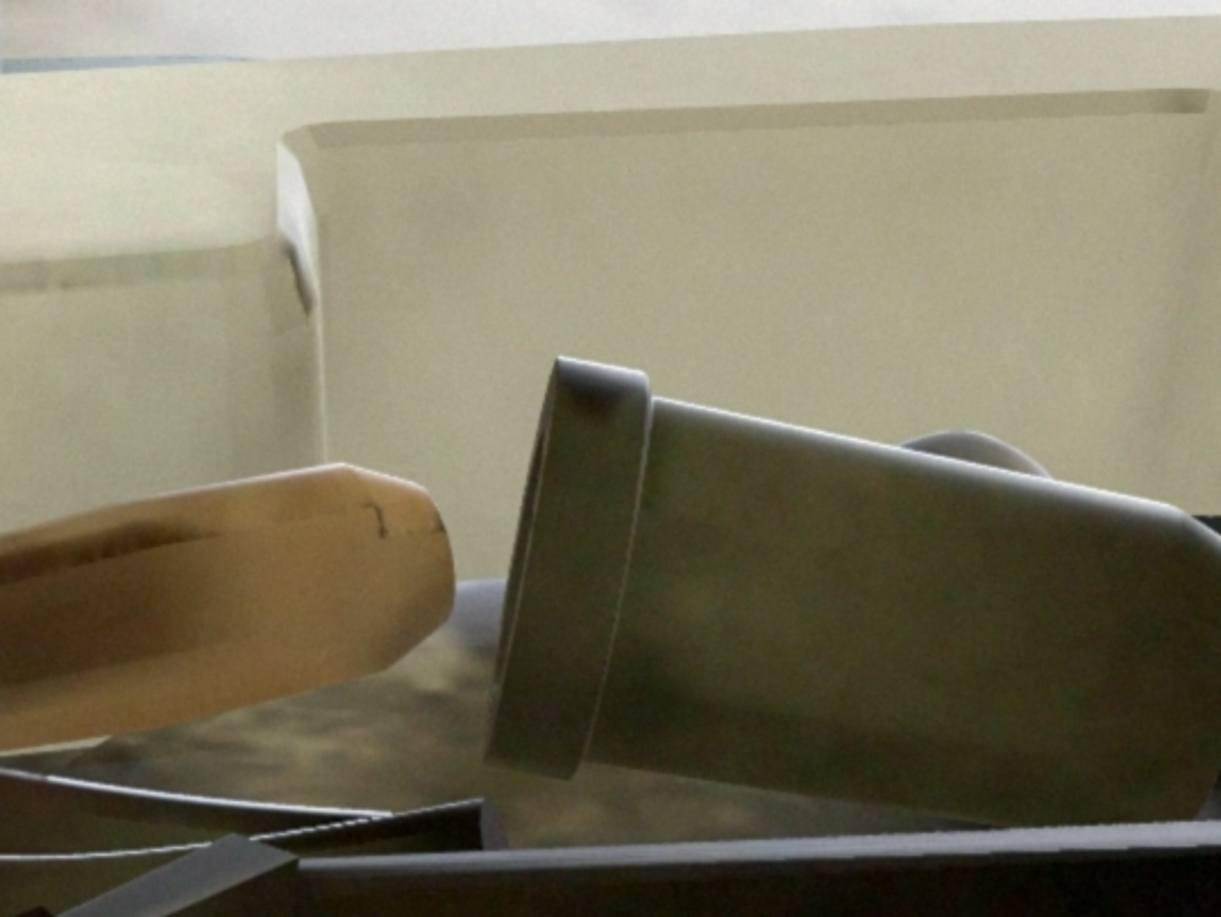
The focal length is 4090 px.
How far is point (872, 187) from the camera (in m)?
0.628
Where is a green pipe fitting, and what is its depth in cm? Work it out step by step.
Pixel: (897, 697)
Endpoints: (843, 801), (907, 449)
Apparent size = sqrt((907 - 843)^2 + (801 - 449)^2) = 358 px
Real size ≈ 4.7 cm
Depth = focal length * real size / apparent size = 4090 * 4.7 / 358 = 53.7 cm
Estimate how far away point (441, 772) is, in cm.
55.9
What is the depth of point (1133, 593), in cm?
52.5
